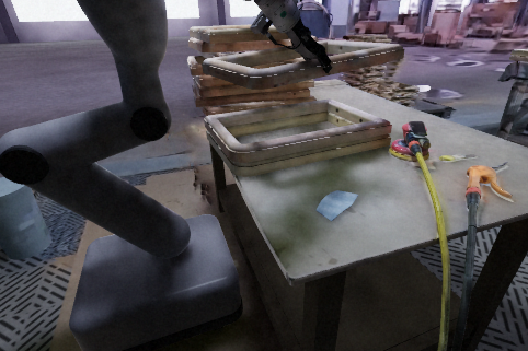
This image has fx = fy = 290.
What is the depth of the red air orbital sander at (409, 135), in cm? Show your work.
True size ≈ 10.8 cm
Opposite edges: (409, 121), (409, 161)
Apparent size = 161 − 121 = 40 px
Distance = focal length × true size / apparent size = 290 × 10.8 / 40 = 78.3 cm
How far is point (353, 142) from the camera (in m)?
0.825
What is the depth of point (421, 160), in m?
0.655
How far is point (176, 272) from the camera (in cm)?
110.2
